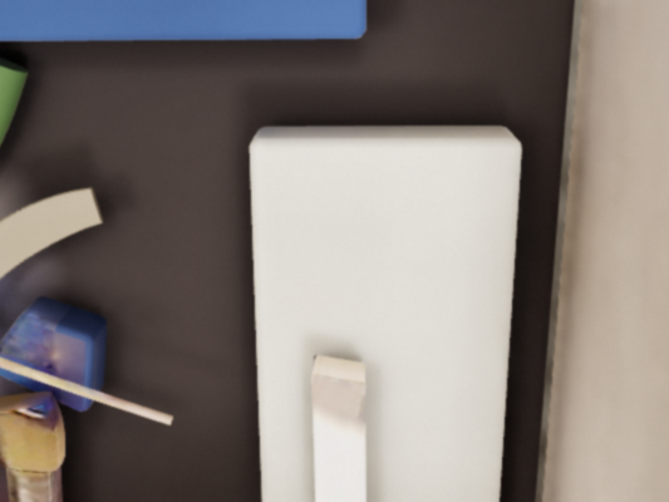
**Question:** For the log: distance between the white rectangular bar at (343, 449) and the paint brush at (35, 459)? In cm, please.
**Answer:** 9.1 centimeters

**Question:** Seen from the camera, which is farther off, the surface at (363, 429) or the surface at (555, 294)?
**Answer:** the surface at (555, 294)

**Question:** What's the depth of the white rectangular bar at (343, 449) in this frame? In cm, please.
**Answer:** 23.1 centimeters

**Question:** please estimate depth for the surface at (630, 249)
In cm, please.
**Answer:** 19.9 centimeters

**Question:** Distance between the surface at (74, 301) and the surface at (630, 249) please
In cm, please.
**Answer:** 15.8 centimeters

**Question:** Could you work out the distance between the surface at (555, 294) and the surface at (222, 33)? In cm, please.
**Answer:** 13.0 centimeters

